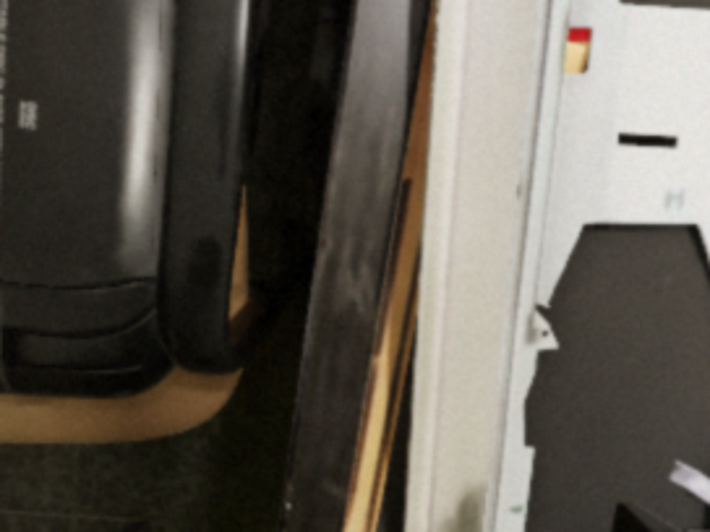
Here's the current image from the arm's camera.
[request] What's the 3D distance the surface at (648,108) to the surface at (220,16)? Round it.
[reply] Roughly 15 centimeters.
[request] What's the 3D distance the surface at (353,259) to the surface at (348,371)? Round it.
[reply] Roughly 3 centimeters.
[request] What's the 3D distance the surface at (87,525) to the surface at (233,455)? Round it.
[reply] Roughly 25 centimeters.
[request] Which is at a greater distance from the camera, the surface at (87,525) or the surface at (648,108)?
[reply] The surface at (87,525).
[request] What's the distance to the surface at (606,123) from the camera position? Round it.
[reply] Roughly 17 centimeters.
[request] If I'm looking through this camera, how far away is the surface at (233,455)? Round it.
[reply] Roughly 98 centimeters.
